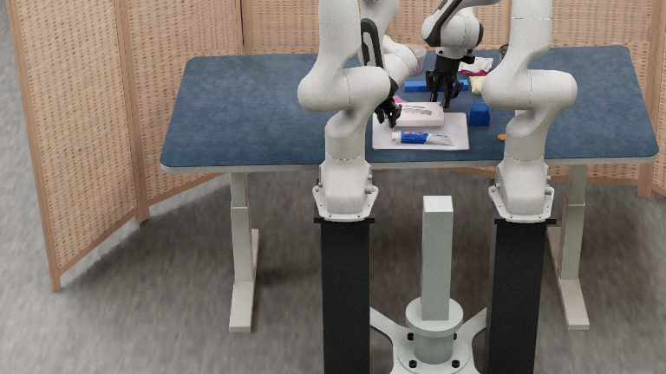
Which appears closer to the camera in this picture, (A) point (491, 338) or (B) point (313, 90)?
(B) point (313, 90)

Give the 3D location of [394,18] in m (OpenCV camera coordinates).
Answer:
(0.223, -0.615, 4.936)

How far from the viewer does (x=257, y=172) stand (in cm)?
531.2

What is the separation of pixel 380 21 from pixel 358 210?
529mm

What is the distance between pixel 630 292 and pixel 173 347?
156.4cm

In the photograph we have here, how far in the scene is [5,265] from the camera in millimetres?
4830

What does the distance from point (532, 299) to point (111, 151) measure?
1.63 metres

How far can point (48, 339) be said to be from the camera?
14.700 ft

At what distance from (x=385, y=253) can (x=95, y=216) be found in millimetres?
1037

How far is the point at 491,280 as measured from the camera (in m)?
4.02

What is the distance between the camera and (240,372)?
4.33m

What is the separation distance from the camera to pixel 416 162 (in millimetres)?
4032

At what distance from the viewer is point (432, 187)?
205.17 inches

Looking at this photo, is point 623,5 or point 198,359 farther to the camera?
point 623,5

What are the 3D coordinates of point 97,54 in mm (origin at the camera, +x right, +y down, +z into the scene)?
(-788, -445, 4533)

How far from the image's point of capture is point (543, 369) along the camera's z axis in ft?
14.18
